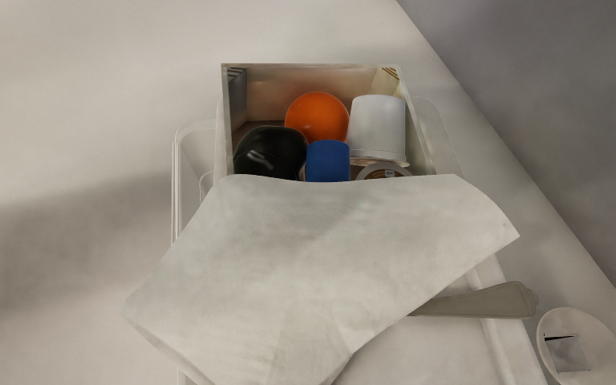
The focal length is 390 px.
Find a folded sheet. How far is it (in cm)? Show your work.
Position in the image: (253, 264)
Edge pixels: (171, 362), (410, 176)
Apparent span = √((410 - 171)² + (362 - 176)²) = 303 px
True span ≈ 16.3 cm
Distance = focal length × true span / apparent span = 390 × 16.3 / 303 = 21.0 cm
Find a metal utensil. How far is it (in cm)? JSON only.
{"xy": [524, 303], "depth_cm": 25.2}
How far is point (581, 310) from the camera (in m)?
0.389
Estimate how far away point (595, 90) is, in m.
0.385
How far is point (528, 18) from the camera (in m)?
0.440
